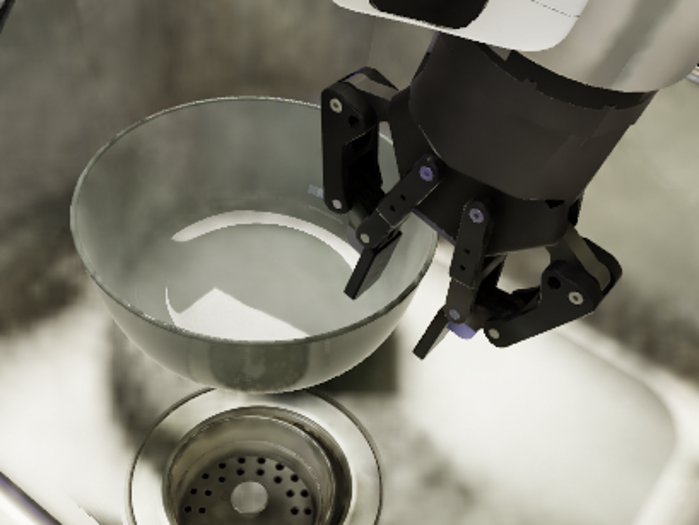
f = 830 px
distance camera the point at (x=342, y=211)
Somewhere near 362 mm.
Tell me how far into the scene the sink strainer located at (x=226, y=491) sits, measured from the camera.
403 mm or so.
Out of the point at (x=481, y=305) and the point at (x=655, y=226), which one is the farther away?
The point at (x=655, y=226) sits farther back.
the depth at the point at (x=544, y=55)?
The point at (x=544, y=55) sits about 230 mm away.
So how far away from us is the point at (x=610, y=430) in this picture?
Roughly 420 mm from the viewpoint.
